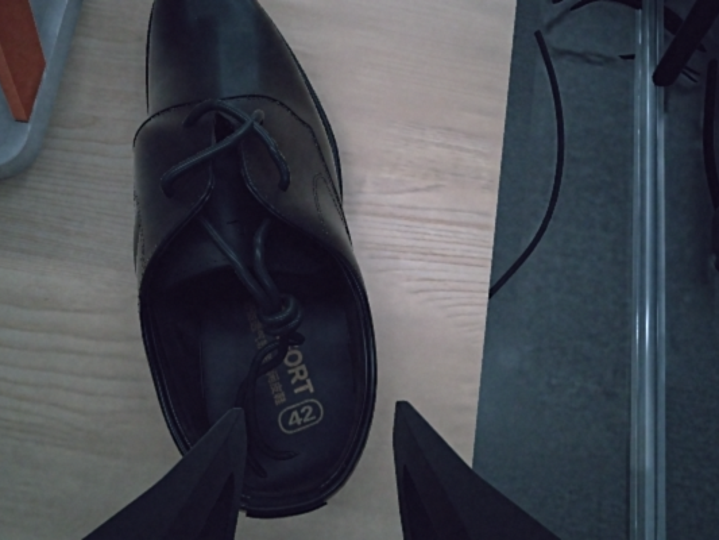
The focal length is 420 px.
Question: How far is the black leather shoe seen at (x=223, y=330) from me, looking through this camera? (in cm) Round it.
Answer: The black leather shoe seen at (x=223, y=330) is at a depth of 19 cm.

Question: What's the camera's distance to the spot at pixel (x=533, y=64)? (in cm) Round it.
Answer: Relative to the camera, the spot at pixel (x=533, y=64) sits at a depth of 113 cm.

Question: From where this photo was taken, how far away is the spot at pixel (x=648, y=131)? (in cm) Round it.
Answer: The distance between the lens and the spot at pixel (x=648, y=131) is 108 cm.

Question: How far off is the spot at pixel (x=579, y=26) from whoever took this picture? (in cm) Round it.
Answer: In camera coordinates, the spot at pixel (x=579, y=26) has a depth of 117 cm.

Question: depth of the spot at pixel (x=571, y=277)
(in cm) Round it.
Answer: The distance between the camera and the spot at pixel (x=571, y=277) comes out to 104 cm.

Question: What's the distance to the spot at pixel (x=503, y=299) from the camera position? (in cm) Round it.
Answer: As far as I can tell, the spot at pixel (x=503, y=299) is 101 cm from the camera.

